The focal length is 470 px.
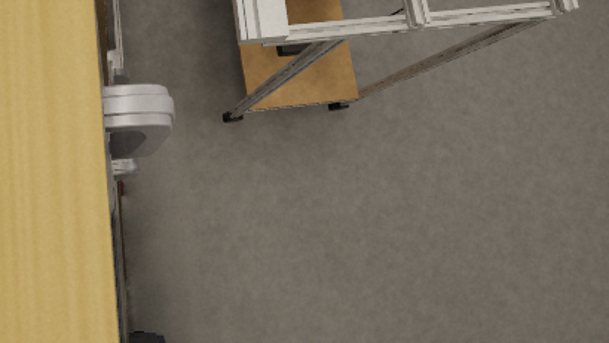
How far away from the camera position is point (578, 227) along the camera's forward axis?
1.640 metres

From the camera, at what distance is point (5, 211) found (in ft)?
0.424

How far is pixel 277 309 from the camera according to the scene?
126.8 centimetres

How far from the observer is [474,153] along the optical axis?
1.531 m

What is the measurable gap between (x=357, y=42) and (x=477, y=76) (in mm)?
381

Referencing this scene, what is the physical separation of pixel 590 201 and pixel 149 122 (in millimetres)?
1693

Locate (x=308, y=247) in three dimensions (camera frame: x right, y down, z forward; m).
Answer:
(-0.022, 0.190, 1.313)

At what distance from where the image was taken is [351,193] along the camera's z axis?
1.372 meters

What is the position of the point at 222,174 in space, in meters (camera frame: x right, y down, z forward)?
(-0.238, 0.003, 1.232)

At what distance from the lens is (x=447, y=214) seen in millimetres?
1481

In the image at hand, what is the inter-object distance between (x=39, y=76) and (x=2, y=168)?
0.033 meters

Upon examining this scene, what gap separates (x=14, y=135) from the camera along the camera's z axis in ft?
0.431

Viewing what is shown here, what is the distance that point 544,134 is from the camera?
1.627m

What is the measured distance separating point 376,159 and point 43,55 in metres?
1.298

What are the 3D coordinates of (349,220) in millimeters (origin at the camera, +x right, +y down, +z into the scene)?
(86, 121, 1365)

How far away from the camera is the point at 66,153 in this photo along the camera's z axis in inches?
5.42

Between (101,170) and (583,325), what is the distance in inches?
67.29
